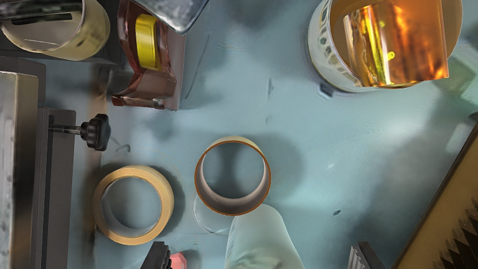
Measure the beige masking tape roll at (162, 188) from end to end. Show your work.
True size ≈ 10.3 cm
Edge pixels: (96, 223), (171, 186)
Size in pixels = √((171 - 96)² + (223 - 186)²) = 84 px
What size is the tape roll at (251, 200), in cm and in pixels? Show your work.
True size ≈ 8.9 cm
Edge pixels: (205, 204), (260, 150)
Size in pixels = √((260 - 205)² + (204 - 150)²) = 77 px
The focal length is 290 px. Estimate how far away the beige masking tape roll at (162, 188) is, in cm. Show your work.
Depth = focal length · true size / size in pixels = 290 · 10.3 / 84 = 35.6 cm
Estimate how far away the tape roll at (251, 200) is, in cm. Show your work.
Depth = focal length · true size / size in pixels = 290 · 8.9 / 77 = 33.5 cm
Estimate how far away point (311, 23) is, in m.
0.35
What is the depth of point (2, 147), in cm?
26.3
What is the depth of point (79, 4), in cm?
28.2
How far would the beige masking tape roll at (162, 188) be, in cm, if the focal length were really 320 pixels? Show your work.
Depth = focal length · true size / size in pixels = 320 · 10.3 / 84 = 39.2 cm
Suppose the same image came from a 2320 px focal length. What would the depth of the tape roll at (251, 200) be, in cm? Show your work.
Depth = focal length · true size / size in pixels = 2320 · 8.9 / 77 = 268.2 cm
